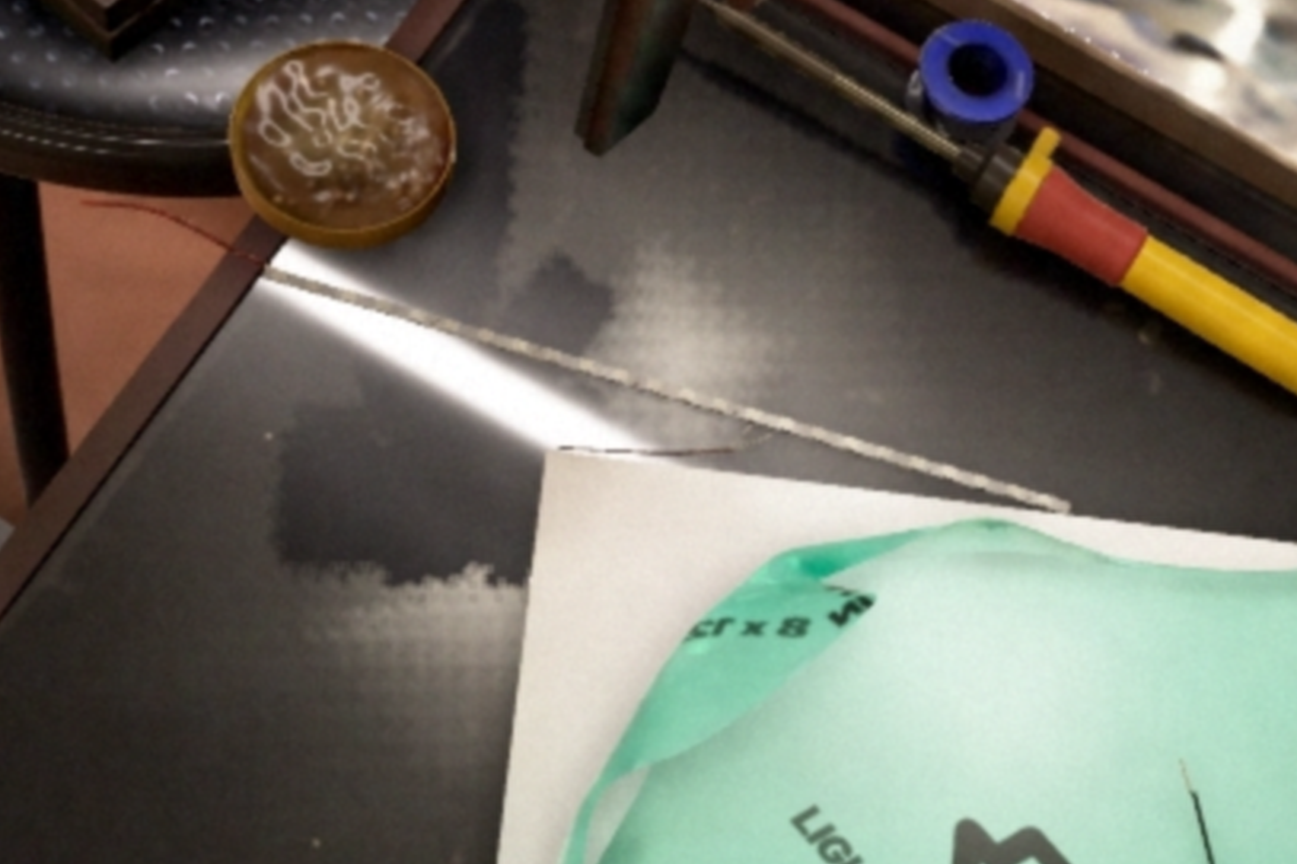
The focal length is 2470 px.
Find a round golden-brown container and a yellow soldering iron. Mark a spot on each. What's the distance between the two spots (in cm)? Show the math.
Round golden-brown container: pixel (304, 122), depth ≈ 59.6 cm
Yellow soldering iron: pixel (1005, 192), depth ≈ 61.8 cm
Difference across the image ≈ 17.0 cm
Depth difference = 61.8 - 59.6 = 2.2 cm
Distance = √(difference across the image² + depth difference²) = √(17.0² + 2.2²) = 17.1 cm
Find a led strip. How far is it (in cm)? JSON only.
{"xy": [339, 294], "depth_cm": 58.9}
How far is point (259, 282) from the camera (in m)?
0.587
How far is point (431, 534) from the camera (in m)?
0.575
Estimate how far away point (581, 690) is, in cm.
56.6
